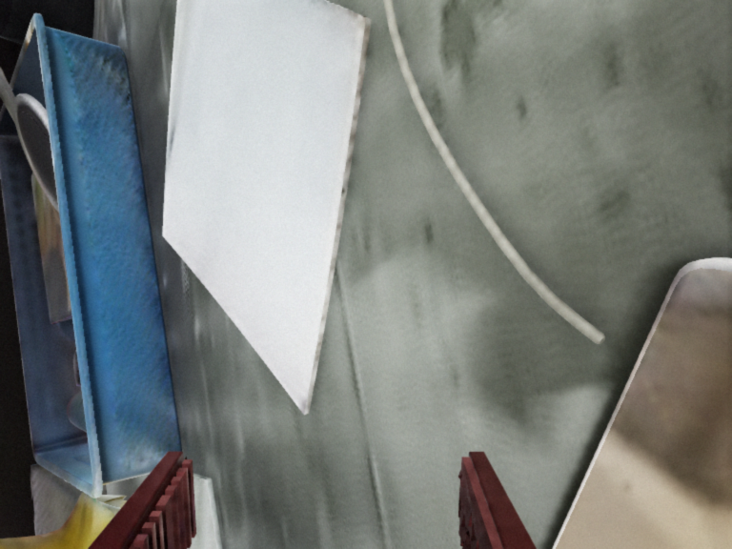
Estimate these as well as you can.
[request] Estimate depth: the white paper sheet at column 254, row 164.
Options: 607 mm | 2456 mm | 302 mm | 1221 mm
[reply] 302 mm
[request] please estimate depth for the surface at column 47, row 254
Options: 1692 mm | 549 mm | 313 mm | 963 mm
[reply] 549 mm
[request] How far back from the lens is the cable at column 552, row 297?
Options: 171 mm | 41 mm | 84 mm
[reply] 171 mm
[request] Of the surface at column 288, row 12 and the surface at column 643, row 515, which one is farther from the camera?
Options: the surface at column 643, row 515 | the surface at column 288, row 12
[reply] the surface at column 288, row 12
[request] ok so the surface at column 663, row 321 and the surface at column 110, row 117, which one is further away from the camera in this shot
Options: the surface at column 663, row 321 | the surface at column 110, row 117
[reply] the surface at column 110, row 117
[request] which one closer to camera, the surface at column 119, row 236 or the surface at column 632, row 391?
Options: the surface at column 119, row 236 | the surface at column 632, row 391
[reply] the surface at column 632, row 391
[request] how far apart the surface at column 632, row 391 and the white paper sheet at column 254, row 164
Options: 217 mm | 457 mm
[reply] 217 mm
